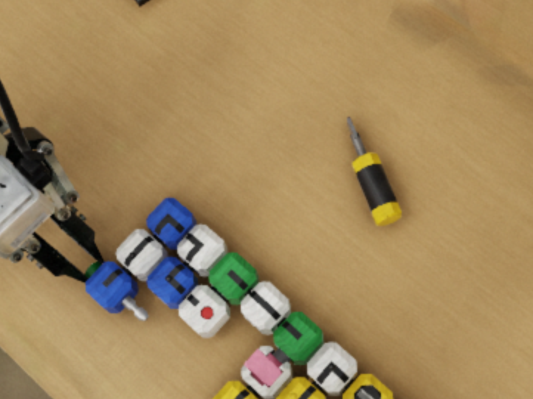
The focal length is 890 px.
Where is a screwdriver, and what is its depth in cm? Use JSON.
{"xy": [386, 207], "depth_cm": 64.5}
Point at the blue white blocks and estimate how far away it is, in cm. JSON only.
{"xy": [179, 296], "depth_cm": 63.4}
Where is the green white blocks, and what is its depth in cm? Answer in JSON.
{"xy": [288, 336], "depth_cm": 61.3}
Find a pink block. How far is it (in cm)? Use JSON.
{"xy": [259, 367], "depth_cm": 60.8}
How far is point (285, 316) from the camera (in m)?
0.632
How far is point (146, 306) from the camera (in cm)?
66.0
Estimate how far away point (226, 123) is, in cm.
70.2
